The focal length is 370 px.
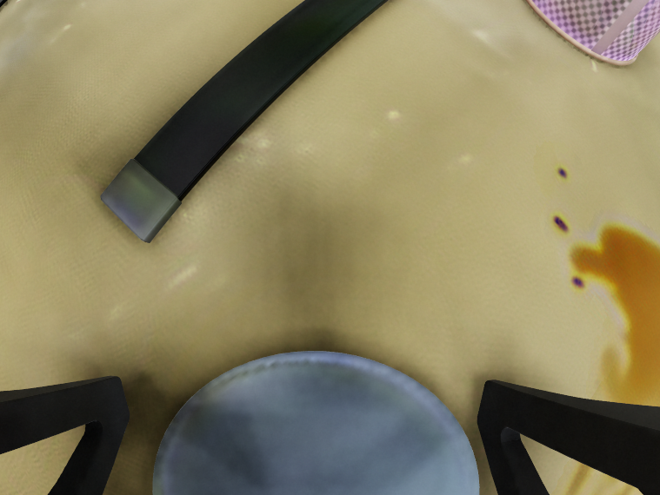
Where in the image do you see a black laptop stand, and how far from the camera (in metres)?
(146,203), 0.108 metres

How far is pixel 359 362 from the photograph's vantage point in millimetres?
98

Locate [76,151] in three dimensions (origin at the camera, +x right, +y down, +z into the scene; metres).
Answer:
(-0.098, -0.038, 0.119)

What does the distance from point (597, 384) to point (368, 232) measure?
0.319 feet

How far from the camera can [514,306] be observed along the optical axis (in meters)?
0.107

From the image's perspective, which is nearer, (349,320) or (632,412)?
(632,412)

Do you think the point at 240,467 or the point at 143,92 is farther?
the point at 143,92

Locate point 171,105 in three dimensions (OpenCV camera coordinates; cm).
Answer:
(-5.8, -5.3, 12.3)

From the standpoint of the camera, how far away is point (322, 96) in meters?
0.123

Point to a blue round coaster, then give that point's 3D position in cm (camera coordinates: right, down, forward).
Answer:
[310,438], at (-0.5, 5.2, 9.2)

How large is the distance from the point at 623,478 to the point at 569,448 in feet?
0.049

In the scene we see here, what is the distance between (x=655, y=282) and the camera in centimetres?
10.9

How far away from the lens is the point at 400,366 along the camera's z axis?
0.337 feet

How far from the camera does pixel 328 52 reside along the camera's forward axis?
0.128m

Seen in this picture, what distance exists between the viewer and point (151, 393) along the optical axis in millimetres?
99

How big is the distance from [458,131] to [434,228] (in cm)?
3.8

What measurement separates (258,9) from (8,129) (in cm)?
12.8

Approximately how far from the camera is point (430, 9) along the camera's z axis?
136 mm

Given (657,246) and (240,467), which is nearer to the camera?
(240,467)
